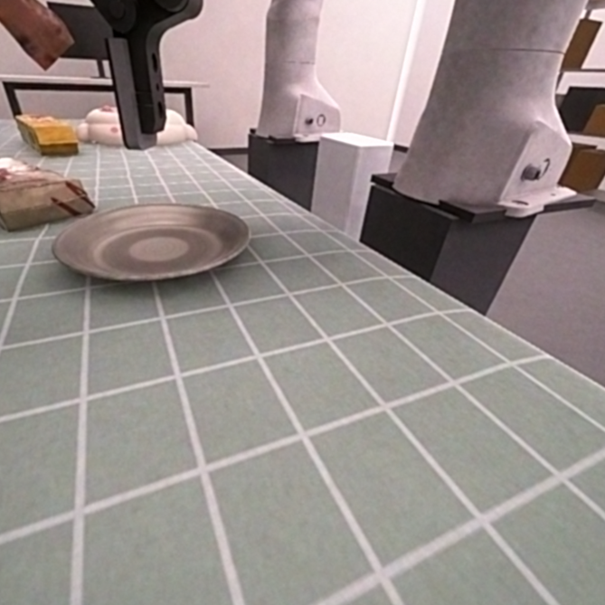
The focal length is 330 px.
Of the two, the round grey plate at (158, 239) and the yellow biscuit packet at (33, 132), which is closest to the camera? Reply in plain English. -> The round grey plate is closer.
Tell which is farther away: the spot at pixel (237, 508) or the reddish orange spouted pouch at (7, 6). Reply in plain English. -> The reddish orange spouted pouch at (7, 6), I'd say.
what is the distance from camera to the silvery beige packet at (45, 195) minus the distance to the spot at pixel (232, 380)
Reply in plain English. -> It's 11.2cm farther away.
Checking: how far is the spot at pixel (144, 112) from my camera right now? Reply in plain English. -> I'd say 12.9cm.
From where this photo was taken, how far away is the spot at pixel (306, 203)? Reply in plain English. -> It's roughly 86.0cm from the lens.
